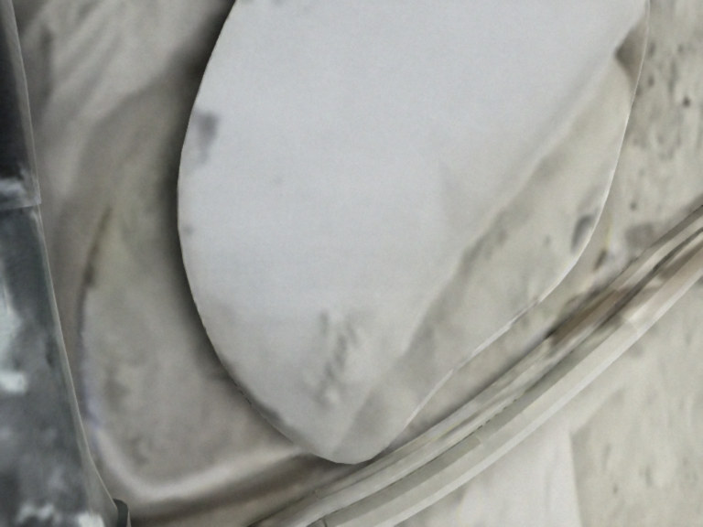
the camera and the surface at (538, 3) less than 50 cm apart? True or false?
True
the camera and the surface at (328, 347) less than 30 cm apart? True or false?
True
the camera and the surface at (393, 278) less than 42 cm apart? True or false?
True
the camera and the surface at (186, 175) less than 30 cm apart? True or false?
True
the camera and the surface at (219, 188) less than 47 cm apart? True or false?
True
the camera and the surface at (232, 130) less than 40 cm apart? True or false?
True
